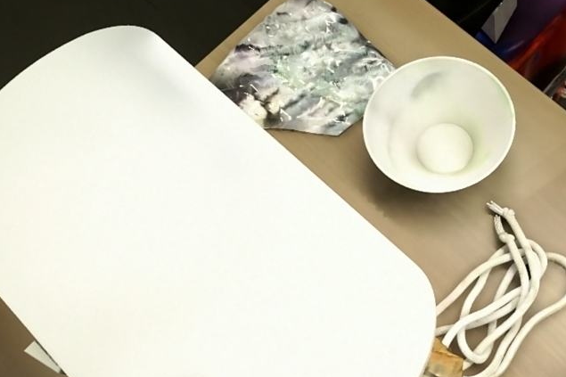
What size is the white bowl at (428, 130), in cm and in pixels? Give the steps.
Physical size ≈ 12.3 cm
Edge pixels: (362, 124), (515, 124)
Size in the image = 515 - 362 = 153 px
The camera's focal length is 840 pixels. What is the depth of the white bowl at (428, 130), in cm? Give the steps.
Depth = focal length · physical size / size in the image = 840 · 12.3 / 153 = 67.5 cm
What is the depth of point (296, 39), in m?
0.771
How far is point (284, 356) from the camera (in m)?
0.364
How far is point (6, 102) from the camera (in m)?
0.429
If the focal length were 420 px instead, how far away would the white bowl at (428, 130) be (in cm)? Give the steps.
Depth = focal length · physical size / size in the image = 420 · 12.3 / 153 = 33.8 cm
